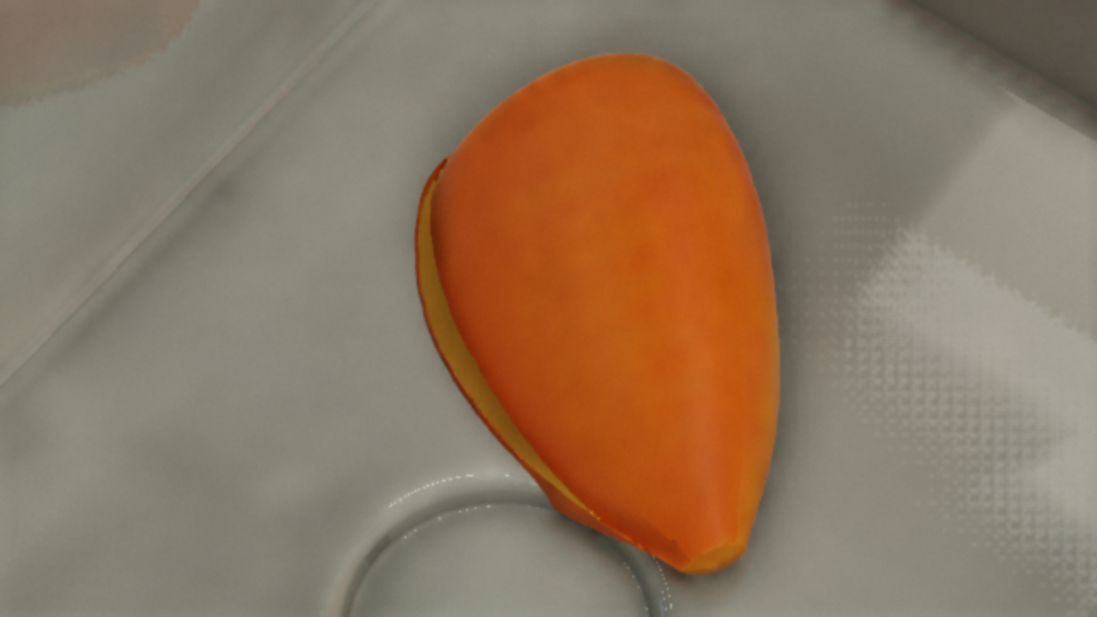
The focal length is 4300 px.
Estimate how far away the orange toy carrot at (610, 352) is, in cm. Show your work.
Actual size ≈ 6.3 cm
Opposite edges: (554, 70), (650, 553)
Size in the image = √((650 − 554)² + (553 − 70)²) = 492 px
Distance = focal length × actual size / size in the image = 4300 × 6.3 / 492 = 55.1 cm
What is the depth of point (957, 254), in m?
0.542
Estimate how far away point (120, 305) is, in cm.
54.0
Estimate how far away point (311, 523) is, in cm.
52.3
